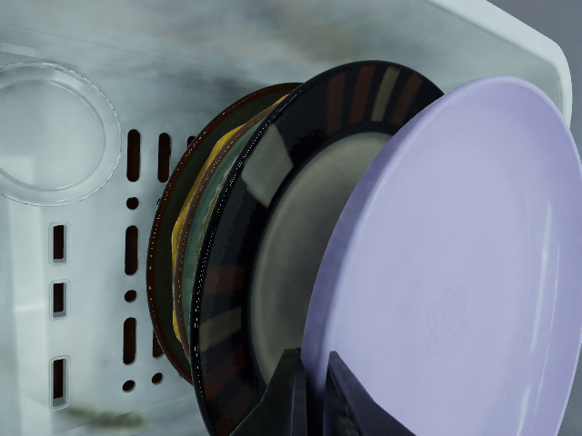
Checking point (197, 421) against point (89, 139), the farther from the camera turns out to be point (197, 421).
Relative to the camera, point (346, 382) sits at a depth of 3.9 inches.
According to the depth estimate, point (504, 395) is 8.8 inches from the camera.
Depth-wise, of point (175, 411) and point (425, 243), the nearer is point (425, 243).
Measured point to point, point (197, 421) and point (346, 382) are 8.5 inches apart.
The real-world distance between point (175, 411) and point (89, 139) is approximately 7.3 inches.
